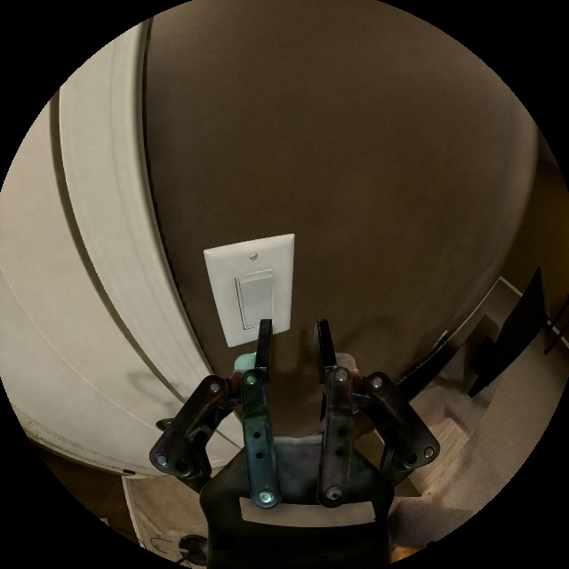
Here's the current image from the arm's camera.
To grasp the light switch @ column 260, row 287, the jaws have to slide left.
The spot at pixel column 151, row 295 lies roughly 10.7 centimetres from the fingertips.
Depth-wise, along the approach, the light switch @ column 260, row 287 lies in front of the fingers by 4.5 centimetres.
Lining my fingers up with the spot at pixel column 160, row 133 takes a sideways move of 8.1 centimetres to the left.
Only counting the approach direction, the spot at pixel column 386, row 270 is forward of the fingertip plane by 12.8 centimetres.
With the gripper as reference, the spot at pixel column 386, row 270 sits to the right.
The approach depth from the fingertips to the spot at pixel column 160, row 133 is about 3.2 centimetres.
